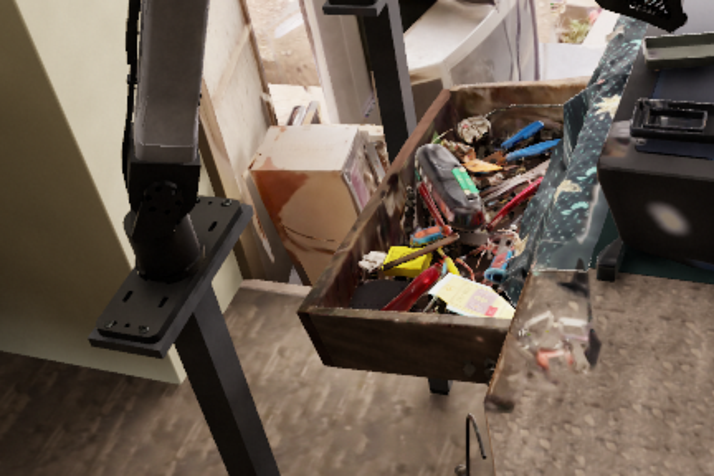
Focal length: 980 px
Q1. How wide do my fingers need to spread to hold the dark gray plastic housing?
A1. Approx. 52 millimetres

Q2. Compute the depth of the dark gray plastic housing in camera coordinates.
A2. Approx. 1239 millimetres

